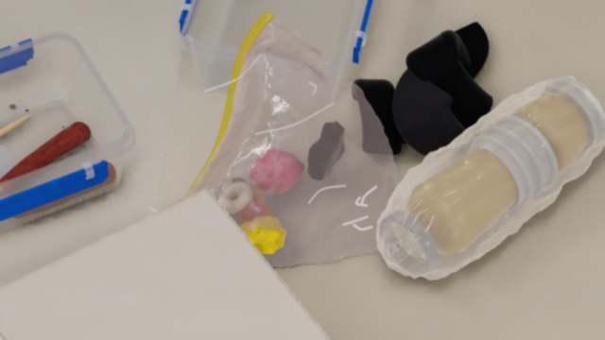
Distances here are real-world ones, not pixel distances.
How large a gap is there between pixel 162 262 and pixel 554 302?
0.34 metres

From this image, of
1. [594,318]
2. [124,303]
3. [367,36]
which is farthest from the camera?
[367,36]

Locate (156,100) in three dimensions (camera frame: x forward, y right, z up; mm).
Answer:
(1665, -113, 54)

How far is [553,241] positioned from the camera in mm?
1580

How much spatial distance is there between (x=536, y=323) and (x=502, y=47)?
0.27 m

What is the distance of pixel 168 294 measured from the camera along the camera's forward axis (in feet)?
4.31

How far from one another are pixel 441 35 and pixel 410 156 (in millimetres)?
98

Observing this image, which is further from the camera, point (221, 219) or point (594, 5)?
point (594, 5)

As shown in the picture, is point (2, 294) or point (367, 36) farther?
point (367, 36)

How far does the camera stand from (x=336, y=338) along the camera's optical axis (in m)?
1.52

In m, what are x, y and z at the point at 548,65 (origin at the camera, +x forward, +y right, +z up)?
(1.696, 0.195, 0.083)

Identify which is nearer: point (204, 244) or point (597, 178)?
point (204, 244)

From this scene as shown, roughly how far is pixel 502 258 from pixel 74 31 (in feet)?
1.31

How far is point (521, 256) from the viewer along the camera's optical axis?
1.57 metres

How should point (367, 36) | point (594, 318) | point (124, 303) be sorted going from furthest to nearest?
point (367, 36)
point (594, 318)
point (124, 303)

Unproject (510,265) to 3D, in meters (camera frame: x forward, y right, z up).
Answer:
(1.564, 0.152, -0.070)

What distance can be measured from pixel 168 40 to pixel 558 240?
1.170 ft

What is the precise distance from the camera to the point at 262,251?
1.55 meters

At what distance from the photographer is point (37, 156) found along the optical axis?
1.60 meters

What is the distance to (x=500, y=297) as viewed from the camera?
5.070 feet

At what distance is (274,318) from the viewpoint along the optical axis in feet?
4.27

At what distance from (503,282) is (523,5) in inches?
11.29

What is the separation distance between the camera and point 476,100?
1624 mm
